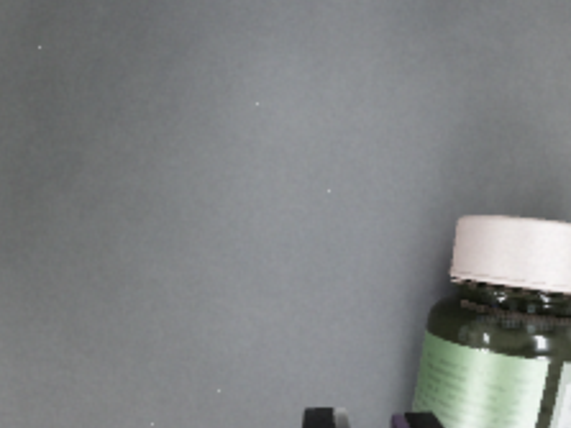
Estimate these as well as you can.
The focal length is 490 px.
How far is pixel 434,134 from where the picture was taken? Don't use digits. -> One hundred seventy-seven millimetres.
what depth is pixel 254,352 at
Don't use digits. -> One hundred seventy-eight millimetres.
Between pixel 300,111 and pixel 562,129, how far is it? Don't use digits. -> One hundred four millimetres.
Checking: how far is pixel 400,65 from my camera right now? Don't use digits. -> One hundred seventy-nine millimetres.
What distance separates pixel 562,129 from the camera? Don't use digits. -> One hundred seventy-two millimetres.
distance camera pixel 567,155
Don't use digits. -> One hundred seventy-one millimetres.
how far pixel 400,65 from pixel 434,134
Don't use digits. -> Thirty millimetres.
